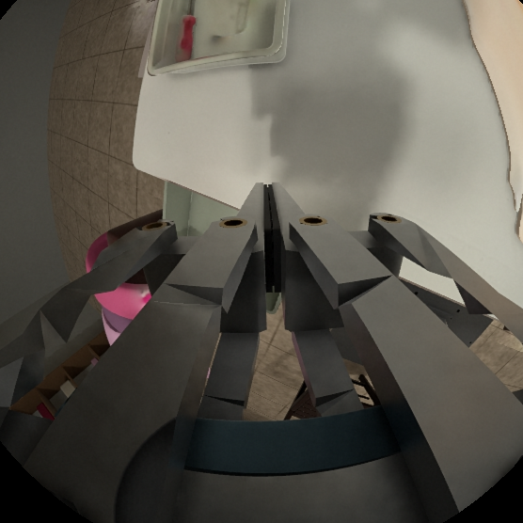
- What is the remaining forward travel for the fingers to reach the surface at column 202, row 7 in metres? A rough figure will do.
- 0.10 metres
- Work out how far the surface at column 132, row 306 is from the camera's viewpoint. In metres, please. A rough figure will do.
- 0.27 metres
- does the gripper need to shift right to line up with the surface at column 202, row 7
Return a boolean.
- False
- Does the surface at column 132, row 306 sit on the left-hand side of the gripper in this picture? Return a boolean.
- True
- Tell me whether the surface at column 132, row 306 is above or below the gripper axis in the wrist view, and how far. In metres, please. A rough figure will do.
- Down: 0.16 metres
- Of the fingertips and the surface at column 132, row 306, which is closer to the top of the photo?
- The fingertips
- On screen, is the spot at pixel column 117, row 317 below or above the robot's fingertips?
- Below
